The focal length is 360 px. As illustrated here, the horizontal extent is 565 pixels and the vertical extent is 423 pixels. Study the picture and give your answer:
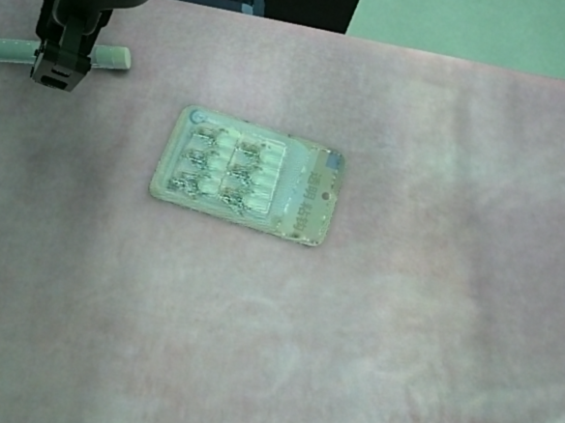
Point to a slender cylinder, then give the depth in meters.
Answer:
[14, 48], 0.339 meters

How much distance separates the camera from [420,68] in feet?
1.36

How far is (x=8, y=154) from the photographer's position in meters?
0.34

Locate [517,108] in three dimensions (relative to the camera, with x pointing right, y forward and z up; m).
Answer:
(0.271, 0.419, 0.119)

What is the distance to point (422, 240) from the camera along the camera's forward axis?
36.6cm

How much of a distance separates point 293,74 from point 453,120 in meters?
0.18

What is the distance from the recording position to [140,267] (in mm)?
326

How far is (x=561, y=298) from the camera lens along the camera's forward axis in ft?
1.22

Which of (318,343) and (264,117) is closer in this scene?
(318,343)

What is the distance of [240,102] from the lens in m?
0.38

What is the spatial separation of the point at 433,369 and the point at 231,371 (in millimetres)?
184

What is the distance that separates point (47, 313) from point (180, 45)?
287 mm

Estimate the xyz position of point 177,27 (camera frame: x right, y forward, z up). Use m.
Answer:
(-0.113, 0.388, 0.199)

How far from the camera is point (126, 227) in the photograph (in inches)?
13.10

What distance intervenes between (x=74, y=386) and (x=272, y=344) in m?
0.16

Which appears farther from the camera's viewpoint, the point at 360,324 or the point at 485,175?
the point at 485,175

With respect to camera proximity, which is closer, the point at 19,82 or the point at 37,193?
the point at 37,193

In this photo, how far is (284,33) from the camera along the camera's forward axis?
404 mm
